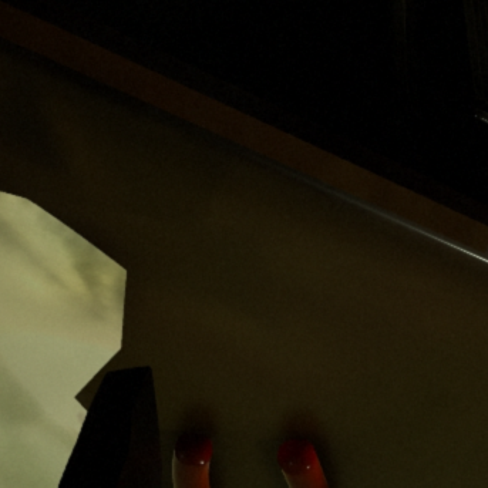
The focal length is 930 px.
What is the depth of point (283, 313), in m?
0.226
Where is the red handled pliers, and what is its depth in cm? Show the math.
Location: (191, 474)
Edges: (172, 460), (210, 460)
Size in the image = 210 − 172 = 38 px
Physical size ≈ 1.1 cm
Distance = focal length × physical size / size in the image = 930 × 1.1 / 38 = 26.9 cm
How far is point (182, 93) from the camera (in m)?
0.182
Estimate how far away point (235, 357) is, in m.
0.241
